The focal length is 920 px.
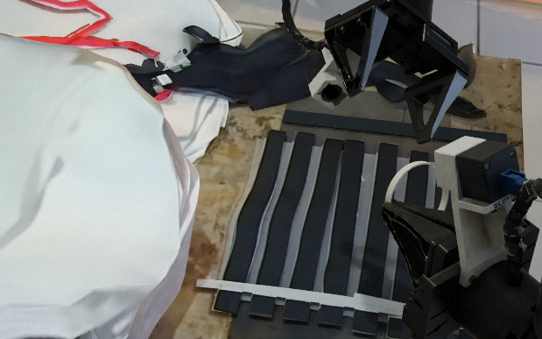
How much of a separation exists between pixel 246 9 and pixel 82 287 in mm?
1357

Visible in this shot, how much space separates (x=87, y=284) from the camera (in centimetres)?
75.6

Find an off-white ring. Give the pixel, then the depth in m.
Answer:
[396,177], 0.692 m

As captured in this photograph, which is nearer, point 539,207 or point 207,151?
point 207,151

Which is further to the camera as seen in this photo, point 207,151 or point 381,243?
point 207,151

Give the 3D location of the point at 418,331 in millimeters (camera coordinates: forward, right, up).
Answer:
(627, 100, -110)

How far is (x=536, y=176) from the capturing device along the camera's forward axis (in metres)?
1.69

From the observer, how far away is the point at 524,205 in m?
0.55

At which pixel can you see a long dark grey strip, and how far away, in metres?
[328, 122], 1.185 metres

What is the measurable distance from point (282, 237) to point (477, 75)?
1.335 ft

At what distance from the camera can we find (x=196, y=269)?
3.310 ft

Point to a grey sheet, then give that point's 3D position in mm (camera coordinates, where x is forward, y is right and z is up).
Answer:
(360,233), at (1046, 101, -72)

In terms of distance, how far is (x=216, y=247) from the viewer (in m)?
1.03

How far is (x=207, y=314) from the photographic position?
3.161ft

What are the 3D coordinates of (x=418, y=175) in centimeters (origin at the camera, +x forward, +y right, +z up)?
(111.1, 17.8, -0.7)

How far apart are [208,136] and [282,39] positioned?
0.21 meters

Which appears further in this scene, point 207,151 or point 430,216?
point 207,151

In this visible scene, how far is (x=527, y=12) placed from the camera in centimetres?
207.7

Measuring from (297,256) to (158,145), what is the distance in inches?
8.27

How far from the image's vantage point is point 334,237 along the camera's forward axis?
3.401ft
